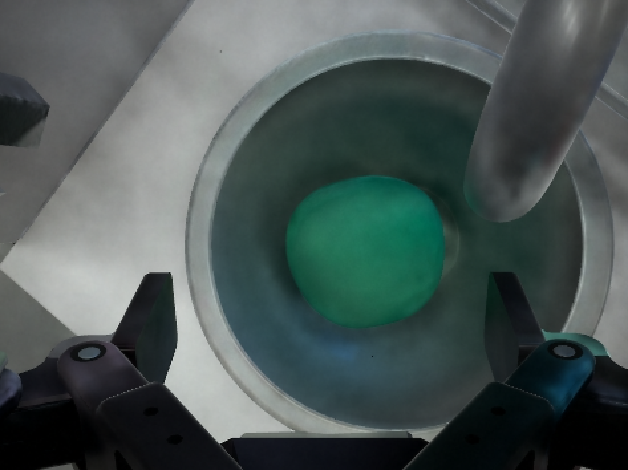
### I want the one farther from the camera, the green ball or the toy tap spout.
the green ball

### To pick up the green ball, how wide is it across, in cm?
about 6.5 cm

